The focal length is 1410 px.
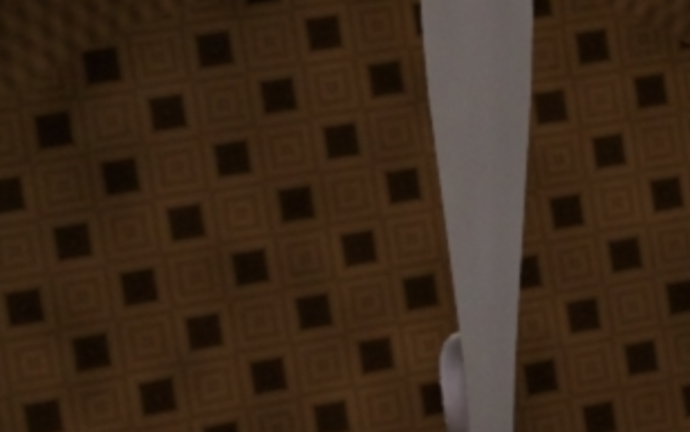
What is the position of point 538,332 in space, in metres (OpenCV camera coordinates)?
(0.050, 0.030, 0.360)

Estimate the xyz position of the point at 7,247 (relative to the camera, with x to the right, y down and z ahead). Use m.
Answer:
(-0.080, 0.007, 0.344)

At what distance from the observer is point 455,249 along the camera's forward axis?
0.225 metres

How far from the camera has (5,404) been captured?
0.346m

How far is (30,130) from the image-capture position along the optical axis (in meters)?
0.344

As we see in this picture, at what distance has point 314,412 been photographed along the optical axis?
0.354 m

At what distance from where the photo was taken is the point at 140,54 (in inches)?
13.60

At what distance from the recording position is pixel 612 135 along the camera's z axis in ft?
1.179

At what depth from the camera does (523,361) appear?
0.360 m

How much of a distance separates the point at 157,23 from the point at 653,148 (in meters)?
0.129

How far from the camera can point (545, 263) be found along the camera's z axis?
0.359 metres
